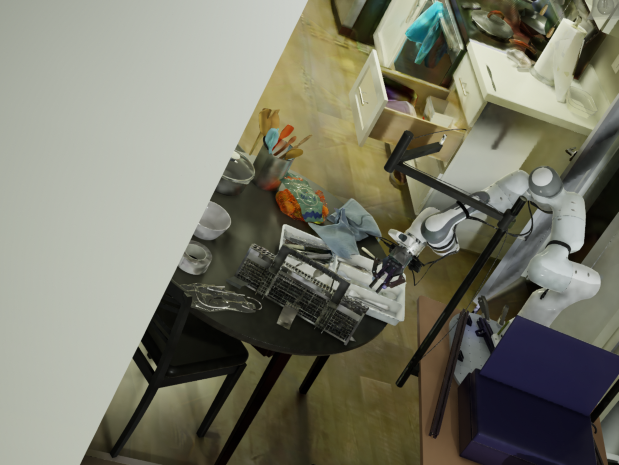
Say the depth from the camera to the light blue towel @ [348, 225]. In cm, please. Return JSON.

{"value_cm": 499}

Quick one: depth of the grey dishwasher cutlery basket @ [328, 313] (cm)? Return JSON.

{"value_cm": 445}

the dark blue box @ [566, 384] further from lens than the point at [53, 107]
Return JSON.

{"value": true}

